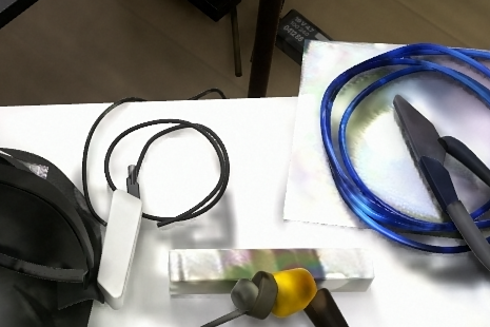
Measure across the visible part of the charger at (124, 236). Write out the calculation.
True span ≈ 2.6 cm
Edges: (105, 233), (136, 239)
Span in the image = √((136 − 105)² + (239 − 233)²) = 32 px
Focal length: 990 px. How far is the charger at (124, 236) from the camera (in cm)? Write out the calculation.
Distance = focal length × true span / span in the image = 990 × 2.6 / 32 = 80.4 cm
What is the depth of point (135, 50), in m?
1.828
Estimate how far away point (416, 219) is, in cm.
84.0
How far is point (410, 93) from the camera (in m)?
0.907
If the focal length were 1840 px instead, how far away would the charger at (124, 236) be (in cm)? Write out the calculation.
Distance = focal length × true span / span in the image = 1840 × 2.6 / 32 = 149.5 cm
